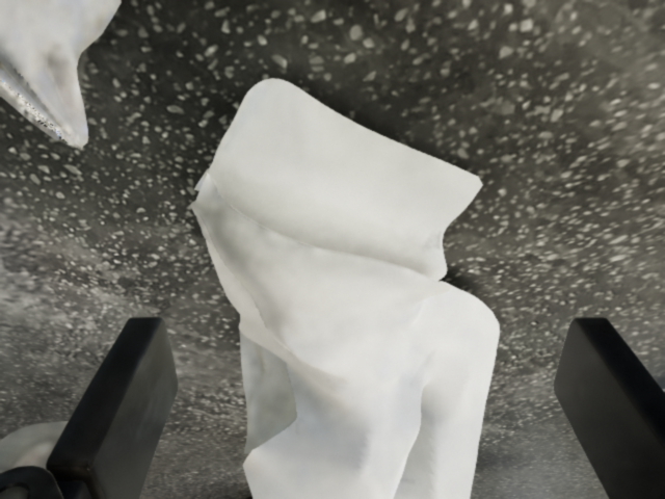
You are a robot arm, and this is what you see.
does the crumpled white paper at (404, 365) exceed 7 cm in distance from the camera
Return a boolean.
true

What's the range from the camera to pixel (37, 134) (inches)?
5 in

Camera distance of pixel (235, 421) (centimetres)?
28 cm

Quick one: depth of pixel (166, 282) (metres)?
0.18 m

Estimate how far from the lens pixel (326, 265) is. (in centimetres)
12 cm

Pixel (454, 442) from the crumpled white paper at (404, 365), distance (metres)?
0.04 m

